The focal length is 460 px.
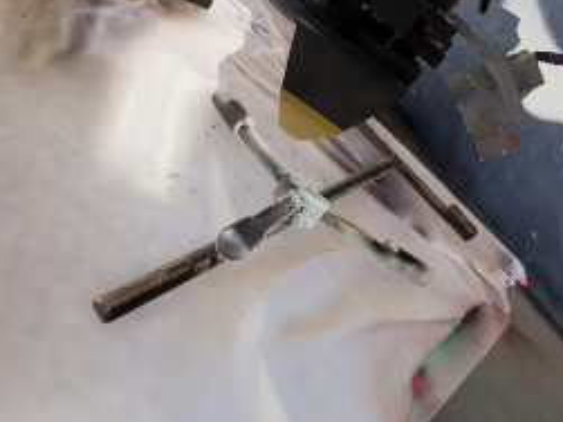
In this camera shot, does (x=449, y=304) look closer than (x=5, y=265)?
No

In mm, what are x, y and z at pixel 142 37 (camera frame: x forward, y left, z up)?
(319, 108, 125)

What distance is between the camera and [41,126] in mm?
217

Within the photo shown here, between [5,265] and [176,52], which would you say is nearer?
[5,265]

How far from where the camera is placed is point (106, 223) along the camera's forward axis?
0.202 meters

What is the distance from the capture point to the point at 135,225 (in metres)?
0.209

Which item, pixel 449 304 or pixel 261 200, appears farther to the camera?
pixel 449 304

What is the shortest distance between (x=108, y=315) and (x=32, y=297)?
0.103 feet

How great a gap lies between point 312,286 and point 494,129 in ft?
0.421

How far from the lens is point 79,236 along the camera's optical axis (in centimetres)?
19.1

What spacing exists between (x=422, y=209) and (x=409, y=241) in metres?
0.058

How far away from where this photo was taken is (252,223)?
18.6cm

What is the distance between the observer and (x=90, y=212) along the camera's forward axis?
201 mm

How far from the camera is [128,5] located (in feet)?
1.117

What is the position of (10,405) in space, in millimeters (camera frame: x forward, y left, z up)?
(132, 95, -66)

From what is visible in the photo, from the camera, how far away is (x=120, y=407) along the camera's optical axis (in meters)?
0.155

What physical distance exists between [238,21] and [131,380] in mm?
371

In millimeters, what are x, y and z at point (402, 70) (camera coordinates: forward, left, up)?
(195, -53, 63)

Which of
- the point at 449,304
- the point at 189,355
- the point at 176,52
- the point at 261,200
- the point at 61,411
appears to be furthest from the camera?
the point at 176,52

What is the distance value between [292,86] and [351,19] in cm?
4.1

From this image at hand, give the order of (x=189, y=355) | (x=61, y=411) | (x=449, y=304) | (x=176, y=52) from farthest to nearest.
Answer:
(x=176, y=52), (x=449, y=304), (x=189, y=355), (x=61, y=411)

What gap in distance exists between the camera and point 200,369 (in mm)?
181
